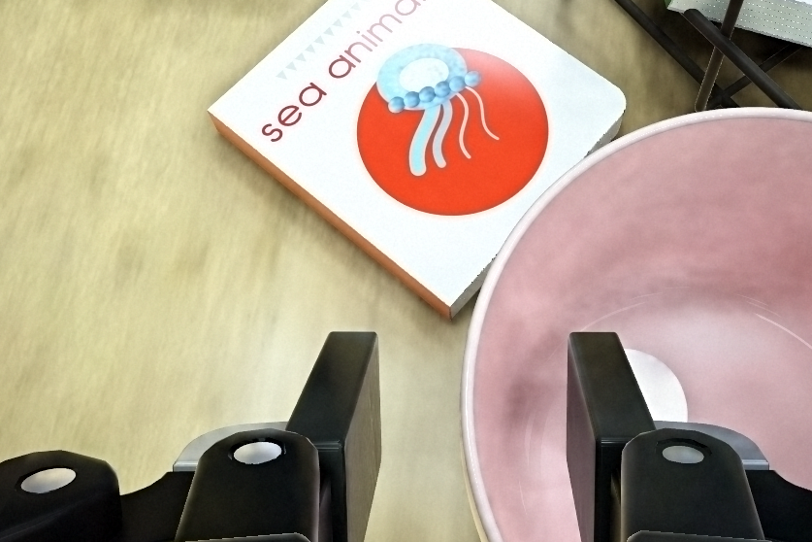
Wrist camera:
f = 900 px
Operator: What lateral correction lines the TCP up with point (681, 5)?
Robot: 0.058 m to the right
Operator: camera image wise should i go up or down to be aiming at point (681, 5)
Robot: up
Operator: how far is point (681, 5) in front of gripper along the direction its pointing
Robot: 0.129 m
